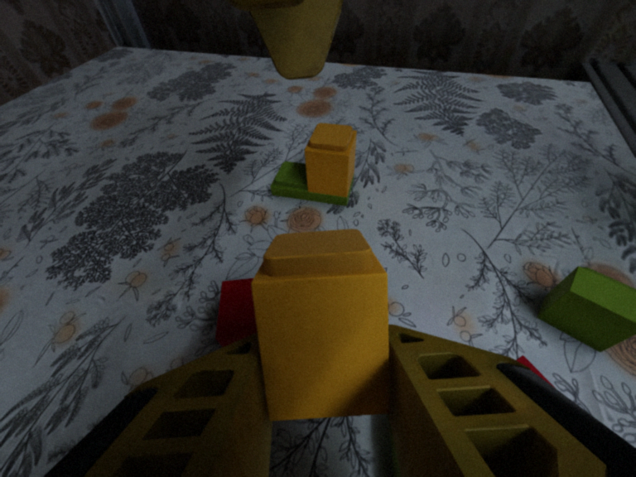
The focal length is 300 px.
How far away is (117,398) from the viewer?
0.155 m

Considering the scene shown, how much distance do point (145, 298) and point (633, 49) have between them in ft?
1.985

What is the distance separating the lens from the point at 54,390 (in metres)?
0.159

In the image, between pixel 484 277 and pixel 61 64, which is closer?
pixel 484 277

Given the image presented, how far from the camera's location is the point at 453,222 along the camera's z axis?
22.4 cm

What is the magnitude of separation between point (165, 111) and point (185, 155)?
0.340 feet

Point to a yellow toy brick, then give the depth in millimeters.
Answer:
(292,291), 69 millimeters

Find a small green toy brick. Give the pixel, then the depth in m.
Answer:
[590,291], 0.148 m

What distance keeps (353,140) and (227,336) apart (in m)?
0.153

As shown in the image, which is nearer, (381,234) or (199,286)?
(199,286)

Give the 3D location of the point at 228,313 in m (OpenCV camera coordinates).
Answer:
(-0.044, 0.037, 0.149)

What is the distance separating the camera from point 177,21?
519mm

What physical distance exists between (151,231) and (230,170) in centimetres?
8.7

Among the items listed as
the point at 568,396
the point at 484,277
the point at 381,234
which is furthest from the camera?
the point at 381,234

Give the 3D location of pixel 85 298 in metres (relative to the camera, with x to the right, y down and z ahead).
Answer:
(-0.151, 0.039, 0.194)

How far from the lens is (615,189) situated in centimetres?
24.0

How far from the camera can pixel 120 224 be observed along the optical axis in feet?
0.775

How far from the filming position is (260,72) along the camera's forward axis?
1.361 ft

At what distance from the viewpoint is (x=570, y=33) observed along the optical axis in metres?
0.381
